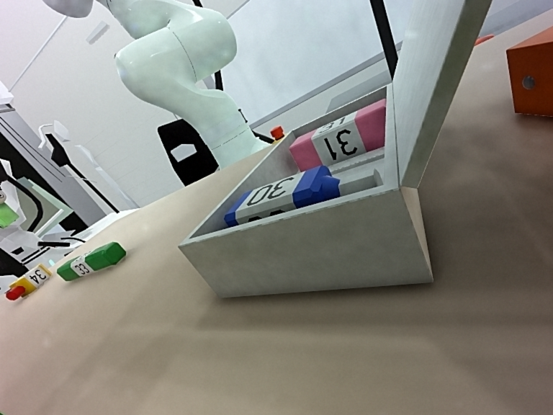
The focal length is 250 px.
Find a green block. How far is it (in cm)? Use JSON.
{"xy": [111, 258], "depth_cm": 20.2}
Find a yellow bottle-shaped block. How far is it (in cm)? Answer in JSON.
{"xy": [37, 276], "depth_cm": 30.3}
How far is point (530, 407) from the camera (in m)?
0.034
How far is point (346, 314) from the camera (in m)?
0.060
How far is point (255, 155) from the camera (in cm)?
32.4
